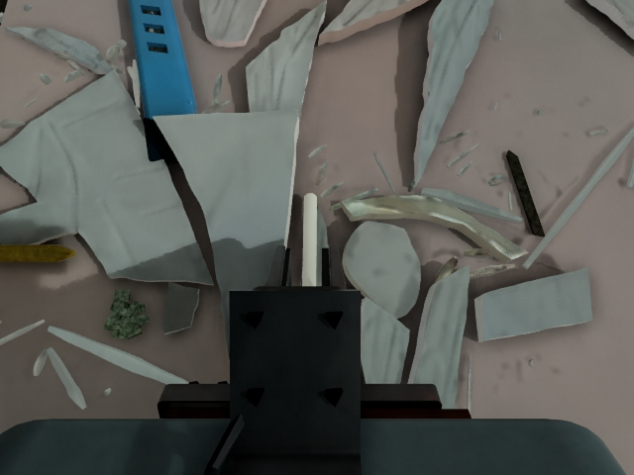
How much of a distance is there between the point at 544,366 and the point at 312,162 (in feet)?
0.53

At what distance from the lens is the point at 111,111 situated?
261 millimetres

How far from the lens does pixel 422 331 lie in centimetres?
22.6

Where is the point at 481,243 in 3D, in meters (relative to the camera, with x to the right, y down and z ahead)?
(0.087, 0.003, 0.242)

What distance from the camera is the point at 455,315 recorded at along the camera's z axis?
0.23 metres

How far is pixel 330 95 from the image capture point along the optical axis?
0.28m

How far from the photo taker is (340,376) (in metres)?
0.10

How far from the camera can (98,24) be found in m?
0.30

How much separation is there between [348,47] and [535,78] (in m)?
0.12

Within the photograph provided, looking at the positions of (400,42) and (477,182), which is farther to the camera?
(400,42)

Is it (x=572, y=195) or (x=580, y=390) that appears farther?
(x=572, y=195)

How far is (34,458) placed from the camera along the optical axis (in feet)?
0.32

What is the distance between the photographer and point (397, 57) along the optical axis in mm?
286

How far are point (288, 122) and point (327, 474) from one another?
0.608ft

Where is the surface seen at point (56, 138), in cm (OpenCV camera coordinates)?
(-14.6, -5.6, 25.9)

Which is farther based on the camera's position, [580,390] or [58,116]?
[58,116]

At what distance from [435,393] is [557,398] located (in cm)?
13.7
